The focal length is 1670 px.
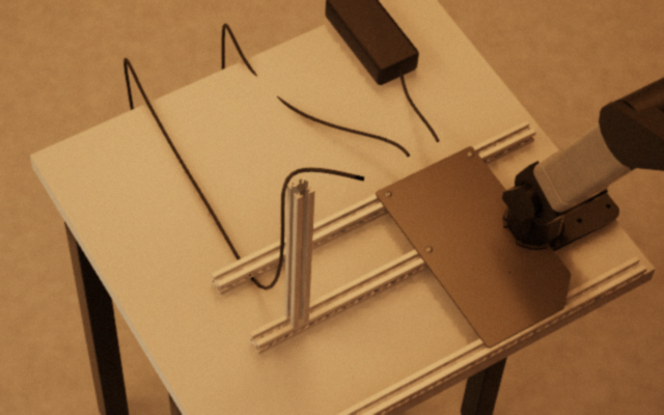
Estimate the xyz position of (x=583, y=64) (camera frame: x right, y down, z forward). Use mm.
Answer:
(429, -243, 2853)

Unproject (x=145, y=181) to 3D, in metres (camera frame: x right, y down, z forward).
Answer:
(-0.213, -0.030, 1.918)

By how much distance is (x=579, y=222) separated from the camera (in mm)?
1891

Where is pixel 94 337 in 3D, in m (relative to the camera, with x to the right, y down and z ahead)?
(-0.315, 0.173, 2.222)

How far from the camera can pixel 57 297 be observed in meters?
2.57

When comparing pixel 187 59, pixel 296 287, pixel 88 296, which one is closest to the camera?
pixel 296 287

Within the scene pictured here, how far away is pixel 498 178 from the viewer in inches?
76.23

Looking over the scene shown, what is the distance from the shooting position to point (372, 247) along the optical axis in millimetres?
1879

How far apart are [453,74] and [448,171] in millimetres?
162

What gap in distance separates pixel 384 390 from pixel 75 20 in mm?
1320

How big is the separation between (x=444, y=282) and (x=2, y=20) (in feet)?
4.28

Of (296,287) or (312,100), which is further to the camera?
(312,100)

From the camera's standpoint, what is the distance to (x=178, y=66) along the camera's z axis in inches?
111.04

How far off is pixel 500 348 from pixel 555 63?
1.15m

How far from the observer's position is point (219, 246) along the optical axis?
1.87 meters

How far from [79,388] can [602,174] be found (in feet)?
3.63

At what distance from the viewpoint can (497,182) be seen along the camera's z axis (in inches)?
75.03

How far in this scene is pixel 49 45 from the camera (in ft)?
9.31

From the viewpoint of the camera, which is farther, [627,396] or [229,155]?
[627,396]

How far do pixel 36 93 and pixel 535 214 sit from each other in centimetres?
125.0

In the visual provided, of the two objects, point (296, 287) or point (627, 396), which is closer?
point (296, 287)

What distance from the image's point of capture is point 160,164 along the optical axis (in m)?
1.93

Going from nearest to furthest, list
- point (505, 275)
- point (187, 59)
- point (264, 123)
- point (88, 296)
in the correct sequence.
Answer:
point (505, 275), point (264, 123), point (88, 296), point (187, 59)
